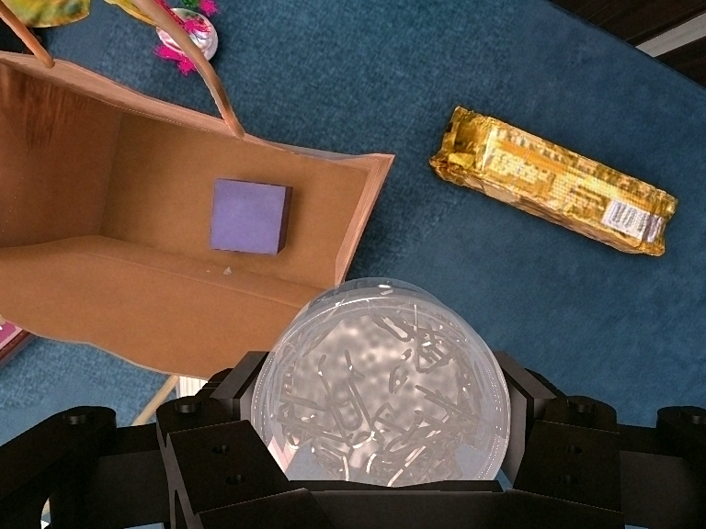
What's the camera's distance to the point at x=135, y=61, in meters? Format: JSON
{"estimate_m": 0.45}
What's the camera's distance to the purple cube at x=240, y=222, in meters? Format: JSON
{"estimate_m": 0.41}
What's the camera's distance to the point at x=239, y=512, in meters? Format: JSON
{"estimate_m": 0.06}
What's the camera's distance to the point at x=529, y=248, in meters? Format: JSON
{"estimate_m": 0.47}
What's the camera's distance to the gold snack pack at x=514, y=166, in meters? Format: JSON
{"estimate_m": 0.42}
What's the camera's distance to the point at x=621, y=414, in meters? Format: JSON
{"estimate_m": 0.49}
